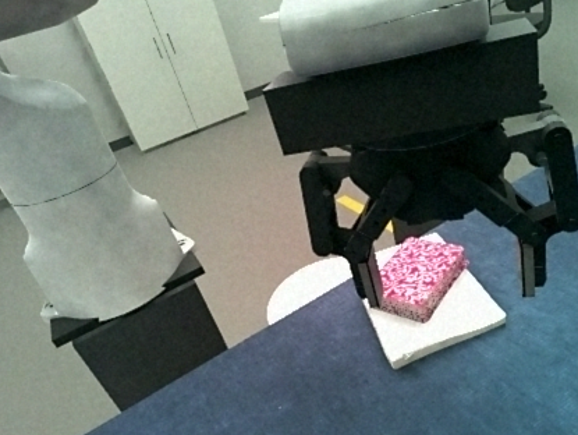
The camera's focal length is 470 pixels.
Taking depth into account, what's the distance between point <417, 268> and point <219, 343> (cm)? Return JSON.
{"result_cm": 29.9}
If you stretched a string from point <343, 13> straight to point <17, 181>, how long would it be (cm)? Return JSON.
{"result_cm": 42.7}
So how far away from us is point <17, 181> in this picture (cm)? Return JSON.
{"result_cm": 47.1}
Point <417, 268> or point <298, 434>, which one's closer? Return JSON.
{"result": "point <298, 434>"}
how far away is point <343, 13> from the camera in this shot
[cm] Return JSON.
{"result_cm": 13.9}
